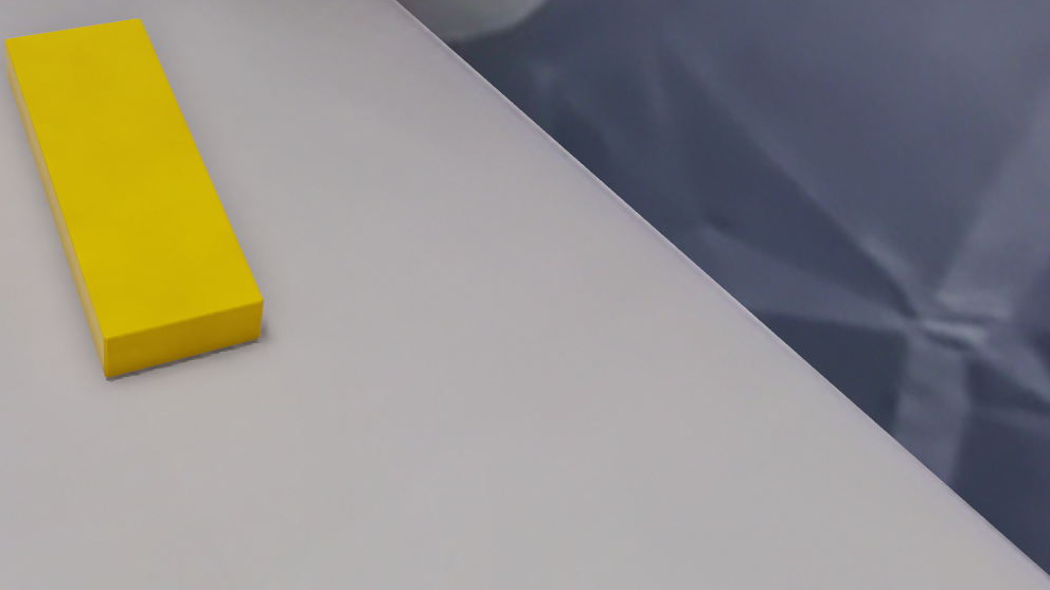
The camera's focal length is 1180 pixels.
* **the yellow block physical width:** 3.2 cm.
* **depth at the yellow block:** 24.7 cm.
